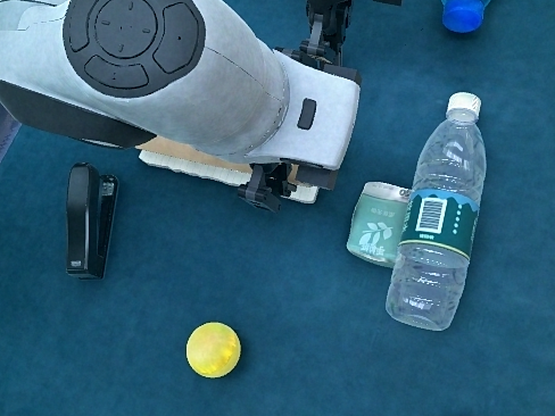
(1) Please estimate how far the yellow ball at (209,354) lies from the clear water bottle at (432,291). Report lengths in mm. Leave out the unit.
Solution: 208
(2) Distance of the surface at (349,246) from the lens, in mm? Leave out the unit.
Solution: 588
(3) How far off is the black stapler at (83,251) from whoever took this picture, in mm? Leave out the unit.
Solution: 630
(4) What distance is there between the black stapler at (83,251) and the surface at (173,368), in mm? Leave out the unit.
Solution: 154
(5) Camera distance of the yellow ball at (209,354), in mm? Leave out the unit.
Solution: 549
(6) Depth estimate for the surface at (32,13), please. Report lengths in mm. Leave out the unit.
Solution: 343
(7) I want to know how far the clear water bottle at (432,291) is from the camera. Report lengths in mm. Leave out the unit.
Solution: 510
(8) nearer the camera? the surface at (460,66) or the surface at (540,299)
Solution: surface at (540,299)
